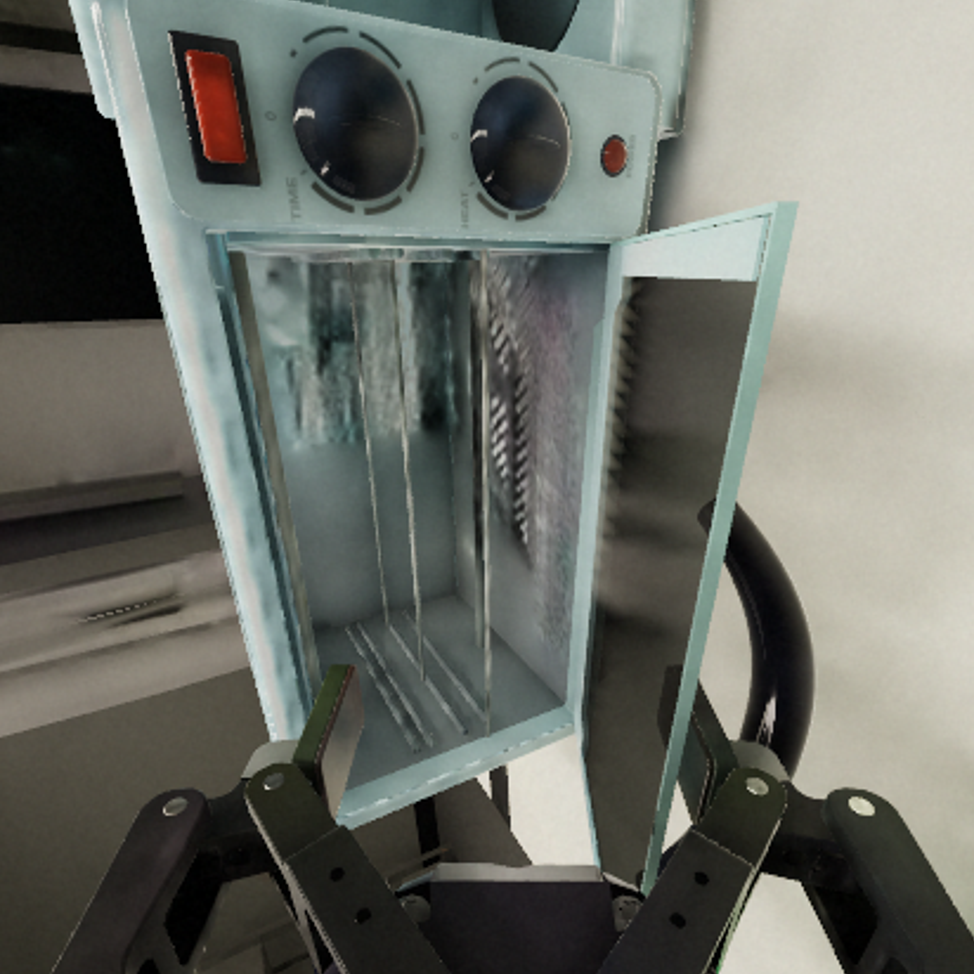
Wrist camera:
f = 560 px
- Looking down the gripper's axis, how far ahead of the tips is the surface at [533, 424]? In metres, please.
- 0.173 m
- alignment move for the surface at [639, 13]? In metres, please.
- right 0.045 m, up 0.184 m
- Relative to my fingertips, how far to the side is the surface at [592, 244]? In metres, please.
- right 0.034 m
- In the wrist camera image, what side-to-side and up-down translation aligns the tool tip with the surface at [533, 424]? In metres, please.
- right 0.016 m, up 0.029 m
- What's the along-axis gap between the gripper tips and the surface at [639, 13]? In metres, please.
- 0.122 m
